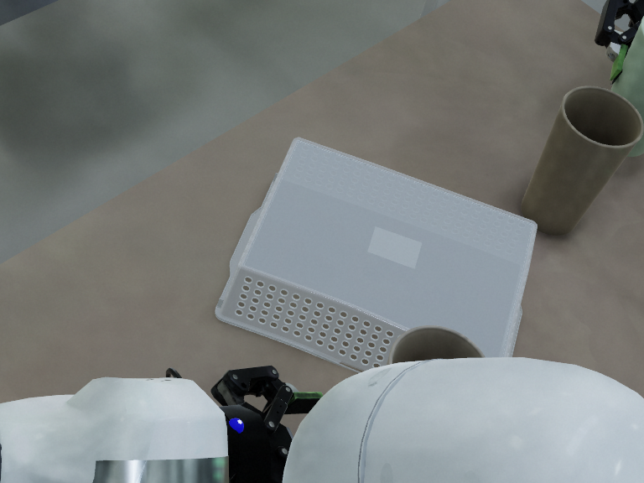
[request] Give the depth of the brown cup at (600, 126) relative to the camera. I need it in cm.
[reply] 127.2
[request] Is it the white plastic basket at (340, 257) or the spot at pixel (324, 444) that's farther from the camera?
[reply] white plastic basket at (340, 257)
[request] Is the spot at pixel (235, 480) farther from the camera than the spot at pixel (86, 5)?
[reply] nope
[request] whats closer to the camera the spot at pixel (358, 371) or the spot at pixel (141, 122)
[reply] spot at pixel (358, 371)
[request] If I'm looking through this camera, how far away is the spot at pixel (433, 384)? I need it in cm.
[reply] 52.5
